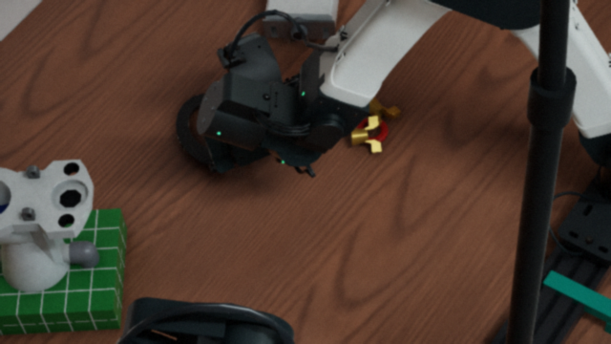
(1) How far does the camera sit from point (244,173)? A rough figure will do.
Solution: 1.7 meters
(2) Which has the lower depth value, point (466,1) or point (219,28)?
Solution: point (466,1)
(3) From the camera, how far is point (246,235)? A rough figure will do.
Solution: 1.6 meters
(4) Could you estimate how far point (7,252) is from the camera? A rough figure will do.
Solution: 1.5 meters
(5) Is it more than 3 meters from the camera to point (413,273)? Answer yes or no.
Solution: no
(6) Need depth of point (107,230) from the camera. A rough figure will do.
Solution: 1.6 meters
(7) Tell me the distance between point (413,273) and point (246,235). A rough figure will do.
Solution: 0.2 meters
